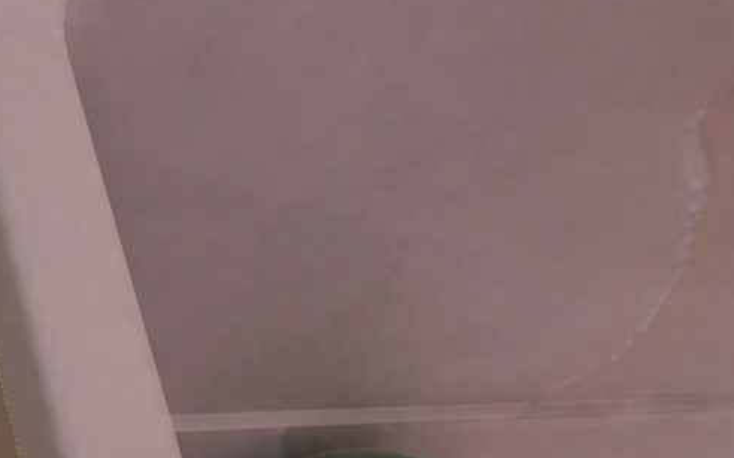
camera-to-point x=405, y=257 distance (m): 0.280
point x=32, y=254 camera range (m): 0.171
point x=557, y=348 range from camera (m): 0.322
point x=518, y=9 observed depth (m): 0.241
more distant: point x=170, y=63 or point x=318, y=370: point x=318, y=370
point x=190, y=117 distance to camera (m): 0.234
